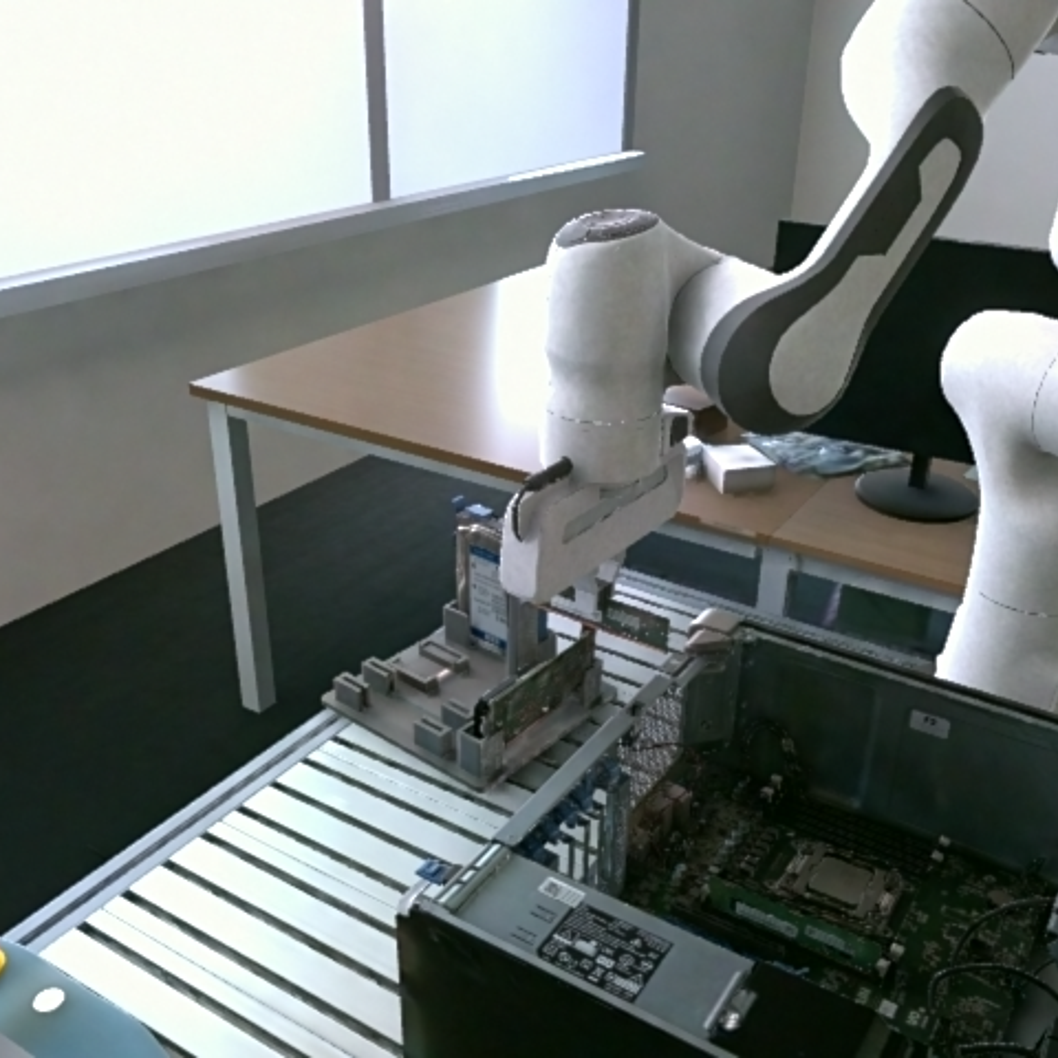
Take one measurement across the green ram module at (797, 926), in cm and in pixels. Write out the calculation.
Physical span: about 13.2 cm
Endpoints: (707, 886), (877, 961)
Apparent span = sqrt((877 - 707)^2 + (961 - 886)^2) = 186 px
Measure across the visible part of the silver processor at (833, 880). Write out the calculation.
Physical span: about 4.7 cm
Endpoints: (811, 871), (870, 895)
Apparent span = sqrt((870 - 811)^2 + (895 - 871)^2) = 64 px
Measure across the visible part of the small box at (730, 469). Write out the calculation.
Physical span: about 12.6 cm
Endpoints: (701, 469), (775, 469)
Apparent span = 775 - 701 = 74 px
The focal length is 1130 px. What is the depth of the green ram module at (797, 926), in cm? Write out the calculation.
Depth = focal length * physical span / apparent span = 1130 * 13.2 / 186 = 80.2 cm
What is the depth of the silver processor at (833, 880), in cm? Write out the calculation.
Depth = focal length * physical span / apparent span = 1130 * 4.7 / 64 = 83.0 cm
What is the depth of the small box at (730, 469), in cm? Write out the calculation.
Depth = focal length * physical span / apparent span = 1130 * 12.6 / 74 = 192.4 cm
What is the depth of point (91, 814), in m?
2.192
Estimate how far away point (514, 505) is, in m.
0.760
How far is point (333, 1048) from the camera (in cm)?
77.1
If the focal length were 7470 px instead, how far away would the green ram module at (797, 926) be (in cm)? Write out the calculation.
Depth = focal length * physical span / apparent span = 7470 * 13.2 / 186 = 530.1 cm
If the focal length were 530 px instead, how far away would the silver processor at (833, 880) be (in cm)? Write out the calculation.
Depth = focal length * physical span / apparent span = 530 * 4.7 / 64 = 38.9 cm
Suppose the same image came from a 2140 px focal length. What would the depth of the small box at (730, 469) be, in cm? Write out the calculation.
Depth = focal length * physical span / apparent span = 2140 * 12.6 / 74 = 364.4 cm
